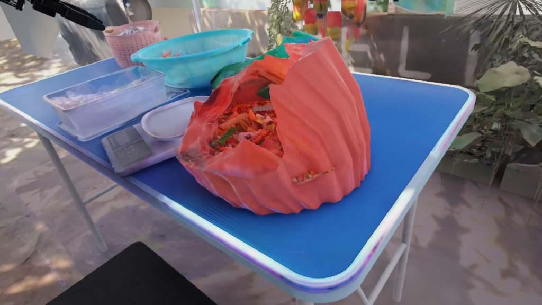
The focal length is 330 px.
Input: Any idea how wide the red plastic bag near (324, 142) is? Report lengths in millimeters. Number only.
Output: 245
